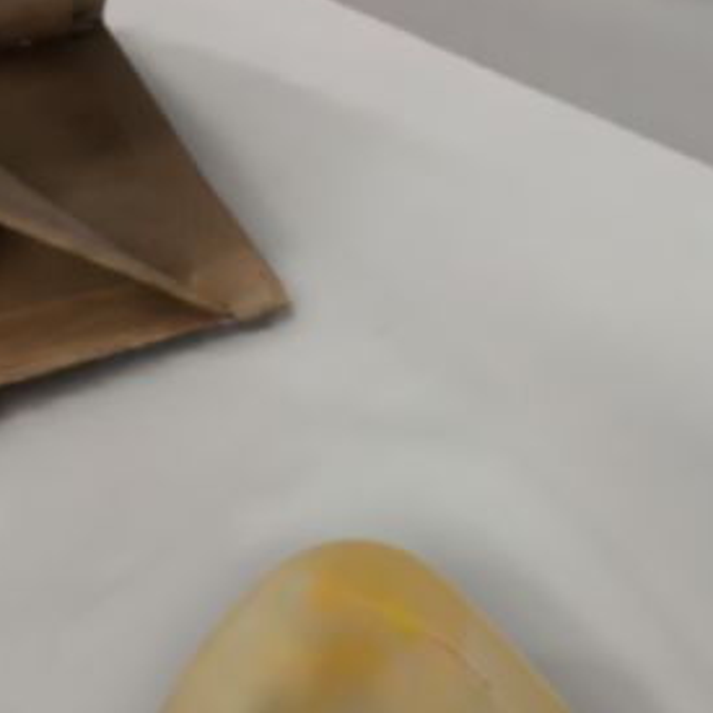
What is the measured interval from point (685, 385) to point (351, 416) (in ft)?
0.263

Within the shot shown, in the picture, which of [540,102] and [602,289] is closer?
[602,289]

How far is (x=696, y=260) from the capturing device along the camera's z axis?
0.604ft

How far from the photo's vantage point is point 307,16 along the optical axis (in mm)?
334

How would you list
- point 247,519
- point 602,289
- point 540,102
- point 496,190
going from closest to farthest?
point 247,519 → point 602,289 → point 496,190 → point 540,102

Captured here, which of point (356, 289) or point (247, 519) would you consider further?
point (356, 289)

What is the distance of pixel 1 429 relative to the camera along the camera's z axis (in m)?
0.149

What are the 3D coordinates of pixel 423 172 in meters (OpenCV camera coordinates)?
(0.024, -0.065, 0.222)

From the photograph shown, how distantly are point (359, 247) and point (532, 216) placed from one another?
0.057m

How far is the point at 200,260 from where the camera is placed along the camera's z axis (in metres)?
0.180

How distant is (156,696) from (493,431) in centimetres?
8.4

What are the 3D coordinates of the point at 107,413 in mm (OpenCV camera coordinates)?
(-58, 13, 151)

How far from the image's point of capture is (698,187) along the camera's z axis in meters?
0.210

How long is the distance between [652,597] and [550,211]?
12.5 cm

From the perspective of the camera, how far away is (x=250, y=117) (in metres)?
0.254

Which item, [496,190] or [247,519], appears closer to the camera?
[247,519]

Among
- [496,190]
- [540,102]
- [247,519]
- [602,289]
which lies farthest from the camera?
[540,102]

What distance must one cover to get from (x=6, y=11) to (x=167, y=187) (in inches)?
4.25

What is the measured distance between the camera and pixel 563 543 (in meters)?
0.125

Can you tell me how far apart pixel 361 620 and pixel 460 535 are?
5.7 cm

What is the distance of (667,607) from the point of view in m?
0.116

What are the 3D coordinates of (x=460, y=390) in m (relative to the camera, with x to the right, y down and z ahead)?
(0.025, 0.007, 0.153)

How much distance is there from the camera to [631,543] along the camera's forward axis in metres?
0.125
